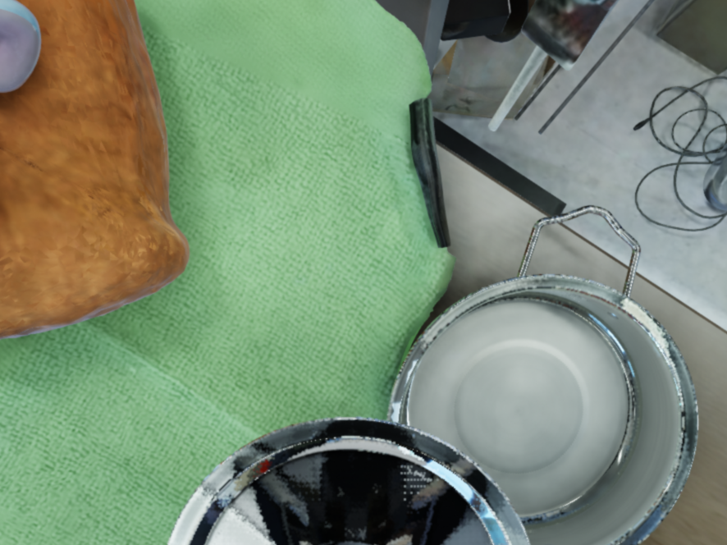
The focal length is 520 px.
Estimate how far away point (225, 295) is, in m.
0.185
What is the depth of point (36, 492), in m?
0.192
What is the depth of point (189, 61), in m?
0.177
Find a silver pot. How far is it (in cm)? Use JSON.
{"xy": [627, 417], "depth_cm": 19.5}
